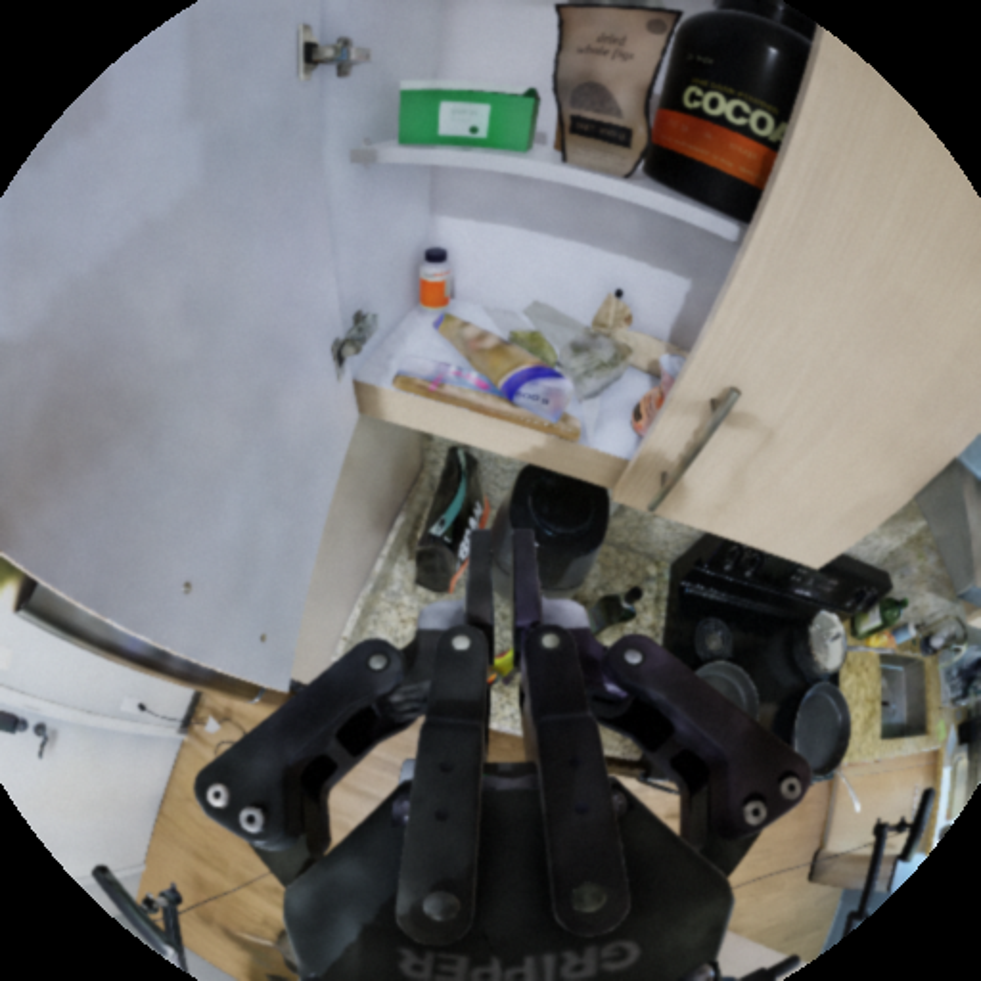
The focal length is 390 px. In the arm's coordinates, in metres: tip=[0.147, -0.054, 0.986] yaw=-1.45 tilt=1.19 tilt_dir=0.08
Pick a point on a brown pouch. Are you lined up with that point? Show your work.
Brown pouch: pixel (612, 96)
Spot straight below the gripper: (454, 703)
Error right in the image ≈ 0.095 m
Error up in the image ≈ 0.376 m
Image right, in the arm's axes = (cos(yaw), sin(yaw)) = (cos(-1.45), sin(-1.45)) = (0.121, -0.993)
Image up, in the arm's axes = (-sin(yaw), cos(yaw)) = (0.993, 0.121)
Move = error right × image right + error up × image up = 0.095 × (0.121, -0.993) + 0.376 × (0.993, 0.121) = (0.385, -0.049) m
Goal = tip + move = (0.147, -0.054) + (0.385, -0.049) = (0.532, -0.103) m
Length of the move = √(0.385² + (-0.049)²) = 0.388 m
Lined up (within 0.02 m)? 0.388 ≥ 0.02, so no
